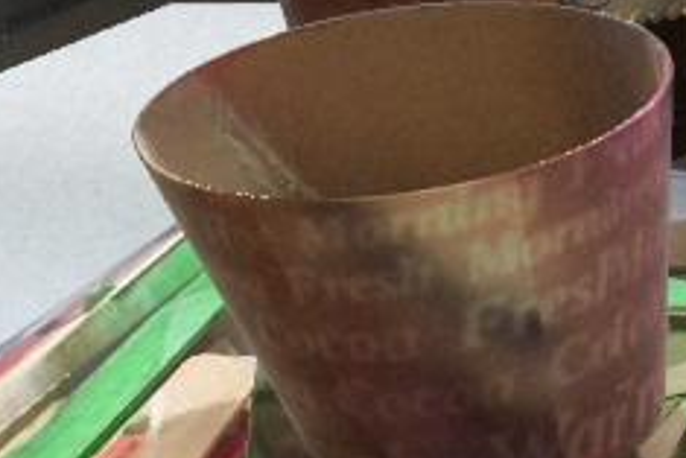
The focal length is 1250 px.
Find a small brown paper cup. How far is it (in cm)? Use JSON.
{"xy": [392, 202], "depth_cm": 13.8}
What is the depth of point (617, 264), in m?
0.149
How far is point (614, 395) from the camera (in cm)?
15.7
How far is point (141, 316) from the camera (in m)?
0.218
